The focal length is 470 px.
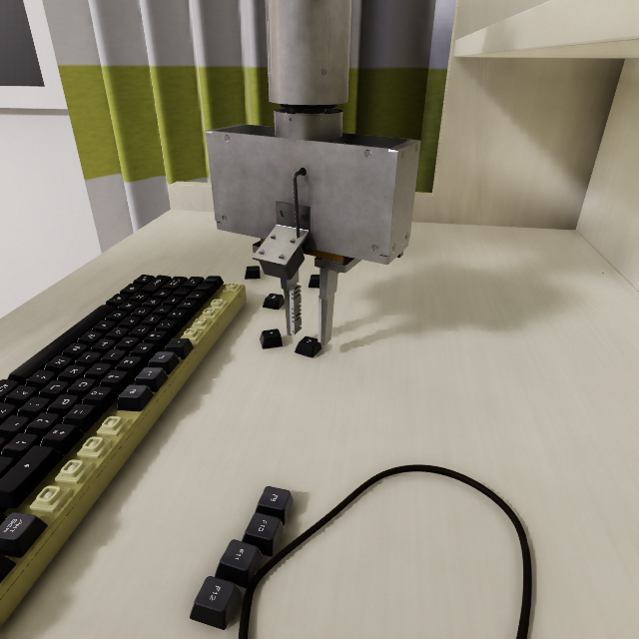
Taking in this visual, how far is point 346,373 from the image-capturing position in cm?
37.5

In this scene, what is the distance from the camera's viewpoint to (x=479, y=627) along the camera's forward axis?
0.208 m

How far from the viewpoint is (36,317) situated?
456 millimetres

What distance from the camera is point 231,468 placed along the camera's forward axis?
0.288 m

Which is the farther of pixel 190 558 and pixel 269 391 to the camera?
pixel 269 391

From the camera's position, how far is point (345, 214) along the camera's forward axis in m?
0.308

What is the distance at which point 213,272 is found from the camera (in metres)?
0.554

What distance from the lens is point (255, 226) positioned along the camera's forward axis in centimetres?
34.9

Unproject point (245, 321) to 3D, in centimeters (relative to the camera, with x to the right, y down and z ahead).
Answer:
(-7.2, 0.2, 44.9)

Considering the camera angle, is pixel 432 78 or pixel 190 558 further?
pixel 432 78

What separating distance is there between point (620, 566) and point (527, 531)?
0.044 m

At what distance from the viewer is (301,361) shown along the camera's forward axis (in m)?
0.390

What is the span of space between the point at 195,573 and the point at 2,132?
1.443 metres

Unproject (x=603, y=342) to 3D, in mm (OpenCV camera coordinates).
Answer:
(256, 21, 419)

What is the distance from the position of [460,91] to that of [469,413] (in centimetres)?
49.1

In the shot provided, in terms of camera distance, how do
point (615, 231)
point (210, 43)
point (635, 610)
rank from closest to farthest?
point (635, 610)
point (615, 231)
point (210, 43)

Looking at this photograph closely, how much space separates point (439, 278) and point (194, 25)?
608mm
